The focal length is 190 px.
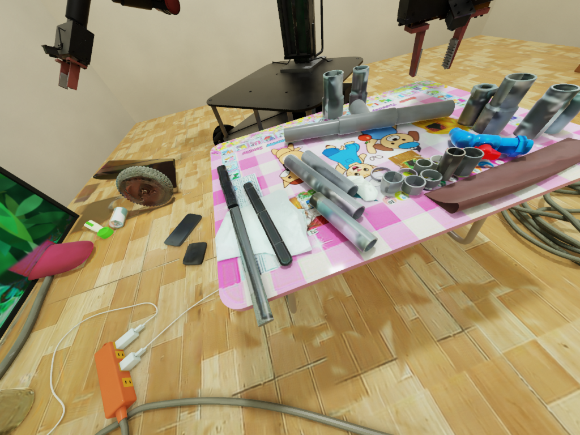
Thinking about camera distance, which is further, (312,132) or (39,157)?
(39,157)

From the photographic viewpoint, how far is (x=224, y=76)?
165.5cm

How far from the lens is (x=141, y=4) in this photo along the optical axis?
0.665 metres

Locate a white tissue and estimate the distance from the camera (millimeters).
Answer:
(294, 241), 271 millimeters

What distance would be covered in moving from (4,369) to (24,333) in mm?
88

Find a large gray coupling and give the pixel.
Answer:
[507, 92]

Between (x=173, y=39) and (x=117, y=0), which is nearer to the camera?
(x=117, y=0)

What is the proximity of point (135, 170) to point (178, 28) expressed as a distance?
1.389 metres

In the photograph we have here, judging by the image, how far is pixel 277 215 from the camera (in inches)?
12.09

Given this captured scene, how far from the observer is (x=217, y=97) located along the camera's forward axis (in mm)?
835

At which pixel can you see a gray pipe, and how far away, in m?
(337,216), 0.260 m

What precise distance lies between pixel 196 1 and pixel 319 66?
121.9 cm

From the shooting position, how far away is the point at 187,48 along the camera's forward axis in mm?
1485

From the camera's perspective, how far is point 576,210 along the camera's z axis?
0.560 meters

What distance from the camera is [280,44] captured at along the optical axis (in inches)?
61.86

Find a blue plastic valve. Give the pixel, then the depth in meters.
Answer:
(493,143), 0.300 meters

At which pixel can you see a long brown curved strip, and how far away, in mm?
(521,166), 290 mm

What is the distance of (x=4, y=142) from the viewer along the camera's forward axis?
87.0 cm

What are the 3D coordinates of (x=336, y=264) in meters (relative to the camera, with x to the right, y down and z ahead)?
(0.061, 0.061, 0.243)

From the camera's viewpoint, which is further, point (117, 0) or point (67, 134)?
point (67, 134)

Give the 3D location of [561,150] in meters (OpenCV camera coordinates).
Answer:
(0.431, -0.106, 0.296)

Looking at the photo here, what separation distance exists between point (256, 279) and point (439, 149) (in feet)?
1.317
